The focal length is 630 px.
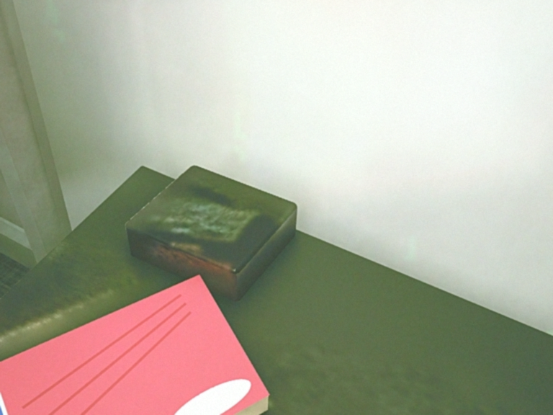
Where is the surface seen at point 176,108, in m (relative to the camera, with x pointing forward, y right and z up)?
(0.719, -0.113, 0.112)

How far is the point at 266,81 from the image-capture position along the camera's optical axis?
624 millimetres

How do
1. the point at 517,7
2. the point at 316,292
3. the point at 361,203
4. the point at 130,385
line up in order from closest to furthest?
the point at 517,7 → the point at 130,385 → the point at 316,292 → the point at 361,203

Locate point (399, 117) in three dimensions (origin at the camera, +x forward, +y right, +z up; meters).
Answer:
(0.568, 0.110, 0.081)

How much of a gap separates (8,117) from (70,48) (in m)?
0.261

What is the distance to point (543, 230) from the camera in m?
0.563

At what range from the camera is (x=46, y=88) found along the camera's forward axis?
83.0cm

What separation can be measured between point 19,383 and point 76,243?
17.3 centimetres

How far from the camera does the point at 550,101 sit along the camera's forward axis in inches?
19.15

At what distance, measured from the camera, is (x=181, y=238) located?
0.593 metres

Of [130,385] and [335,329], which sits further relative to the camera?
[335,329]

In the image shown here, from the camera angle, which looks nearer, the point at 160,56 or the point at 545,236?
the point at 545,236

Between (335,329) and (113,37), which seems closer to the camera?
(335,329)

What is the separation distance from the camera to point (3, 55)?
0.492 metres

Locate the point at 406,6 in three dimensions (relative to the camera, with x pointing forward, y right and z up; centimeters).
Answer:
(50.0, 10.2, 15.8)

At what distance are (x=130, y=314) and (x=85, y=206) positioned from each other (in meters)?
0.459

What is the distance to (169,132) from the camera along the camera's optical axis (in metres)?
0.752

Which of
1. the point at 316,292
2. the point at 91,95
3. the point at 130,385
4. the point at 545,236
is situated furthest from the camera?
the point at 91,95

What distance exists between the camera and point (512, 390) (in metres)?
0.542

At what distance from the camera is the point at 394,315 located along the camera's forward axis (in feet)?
1.944

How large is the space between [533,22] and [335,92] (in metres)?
0.186

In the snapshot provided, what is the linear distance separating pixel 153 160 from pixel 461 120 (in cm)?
41.3

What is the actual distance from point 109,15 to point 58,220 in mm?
229
